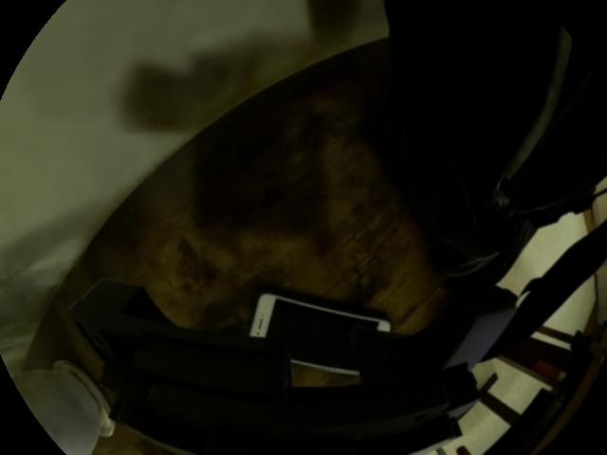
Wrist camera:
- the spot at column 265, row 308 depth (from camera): 201 mm
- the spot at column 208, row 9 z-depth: 109 mm
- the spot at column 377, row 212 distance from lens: 220 mm
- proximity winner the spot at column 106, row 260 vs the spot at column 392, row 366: the spot at column 392, row 366
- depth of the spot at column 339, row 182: 221 mm
